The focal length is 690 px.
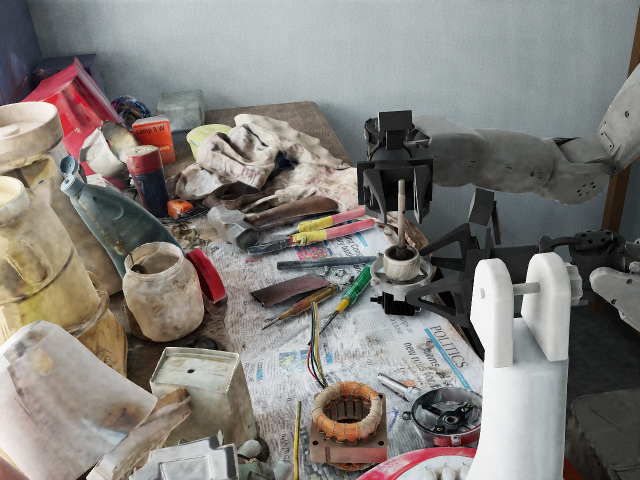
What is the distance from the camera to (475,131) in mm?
1089

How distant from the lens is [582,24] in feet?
5.379

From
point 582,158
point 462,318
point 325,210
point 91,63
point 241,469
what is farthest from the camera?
point 91,63

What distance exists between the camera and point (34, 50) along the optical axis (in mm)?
1492

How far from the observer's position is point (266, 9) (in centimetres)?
154.5

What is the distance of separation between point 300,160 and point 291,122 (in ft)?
1.097

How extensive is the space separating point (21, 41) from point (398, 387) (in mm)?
1122

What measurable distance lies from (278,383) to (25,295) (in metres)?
0.291

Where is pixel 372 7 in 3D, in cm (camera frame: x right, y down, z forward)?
(12.0, -53.1, 156.8)

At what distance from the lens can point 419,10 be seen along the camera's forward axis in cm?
158.2

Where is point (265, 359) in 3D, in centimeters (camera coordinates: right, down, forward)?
(-6.6, 14.5, 83.0)

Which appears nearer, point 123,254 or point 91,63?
point 123,254

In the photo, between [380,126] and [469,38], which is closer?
[380,126]

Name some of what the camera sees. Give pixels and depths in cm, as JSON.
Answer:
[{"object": "dirty plastic jar", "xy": [177, 311], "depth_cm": 84.9}, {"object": "wound stator", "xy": [334, 439], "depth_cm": 66.2}, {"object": "motor rotor", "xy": [407, 264], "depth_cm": 84.1}, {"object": "wooden handled hammer", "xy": [238, 226], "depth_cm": 104.1}]

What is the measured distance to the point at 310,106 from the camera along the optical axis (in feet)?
5.207

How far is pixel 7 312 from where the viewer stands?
2.251 ft

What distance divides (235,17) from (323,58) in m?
0.224

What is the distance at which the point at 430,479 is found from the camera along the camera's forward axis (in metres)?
0.580
